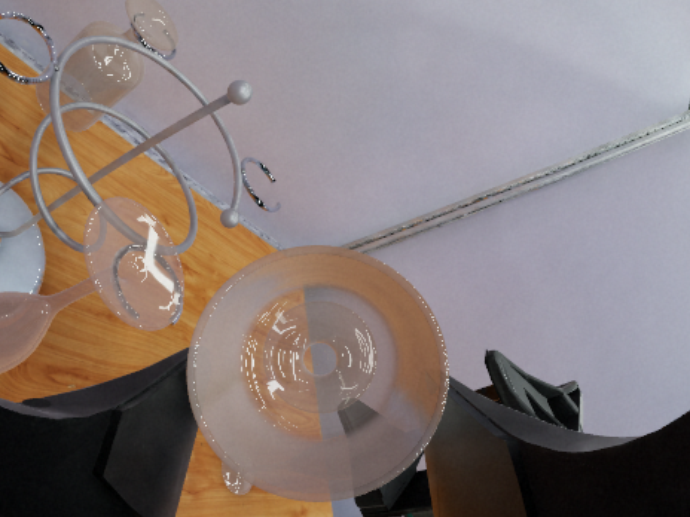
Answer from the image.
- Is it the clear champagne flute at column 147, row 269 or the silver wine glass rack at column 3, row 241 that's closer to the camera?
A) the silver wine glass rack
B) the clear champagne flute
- B
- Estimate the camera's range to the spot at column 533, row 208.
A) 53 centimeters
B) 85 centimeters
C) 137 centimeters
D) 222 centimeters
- B
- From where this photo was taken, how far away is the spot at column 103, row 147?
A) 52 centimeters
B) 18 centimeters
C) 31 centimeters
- A
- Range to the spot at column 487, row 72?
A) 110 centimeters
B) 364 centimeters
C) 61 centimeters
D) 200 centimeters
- C
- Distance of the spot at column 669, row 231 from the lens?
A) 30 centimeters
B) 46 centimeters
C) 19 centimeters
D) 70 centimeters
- D
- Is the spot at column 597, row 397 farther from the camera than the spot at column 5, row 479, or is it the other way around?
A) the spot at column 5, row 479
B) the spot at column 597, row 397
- B
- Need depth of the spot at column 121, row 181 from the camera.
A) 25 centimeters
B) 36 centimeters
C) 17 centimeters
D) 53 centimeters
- D
